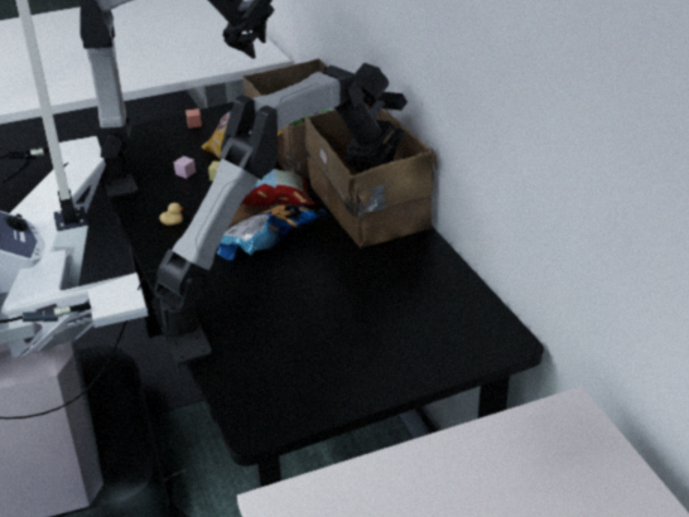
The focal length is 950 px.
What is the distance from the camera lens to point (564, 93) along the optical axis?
58.76 inches

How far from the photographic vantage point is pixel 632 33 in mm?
1305

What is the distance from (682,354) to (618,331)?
5.75 inches

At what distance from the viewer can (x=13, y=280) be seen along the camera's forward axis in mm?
1919

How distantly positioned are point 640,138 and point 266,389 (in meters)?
0.761

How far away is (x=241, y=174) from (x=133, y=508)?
859 millimetres

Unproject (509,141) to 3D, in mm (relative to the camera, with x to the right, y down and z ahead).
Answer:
(291, -206, 1689)

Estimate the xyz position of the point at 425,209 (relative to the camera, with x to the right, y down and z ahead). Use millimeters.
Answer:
(173, -103, 2028)

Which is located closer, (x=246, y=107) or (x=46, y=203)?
(x=246, y=107)

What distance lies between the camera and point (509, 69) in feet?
5.327

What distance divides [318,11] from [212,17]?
1.984ft

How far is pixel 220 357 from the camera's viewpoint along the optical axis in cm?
175.2

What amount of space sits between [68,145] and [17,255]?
0.425 meters

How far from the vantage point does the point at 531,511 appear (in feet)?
4.408

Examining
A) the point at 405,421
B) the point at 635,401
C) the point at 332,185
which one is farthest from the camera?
the point at 405,421

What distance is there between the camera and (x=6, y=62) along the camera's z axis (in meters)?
2.654

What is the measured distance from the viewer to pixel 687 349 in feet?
4.545

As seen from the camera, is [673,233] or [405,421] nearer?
[673,233]

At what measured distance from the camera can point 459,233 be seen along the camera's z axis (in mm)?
1974

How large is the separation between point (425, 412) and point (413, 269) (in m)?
0.602

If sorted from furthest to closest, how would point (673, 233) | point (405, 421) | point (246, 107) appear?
point (405, 421)
point (246, 107)
point (673, 233)

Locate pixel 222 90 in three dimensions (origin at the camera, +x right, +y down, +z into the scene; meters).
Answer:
(-0.413, -0.571, 3.220)

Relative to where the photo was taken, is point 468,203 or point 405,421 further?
point 405,421
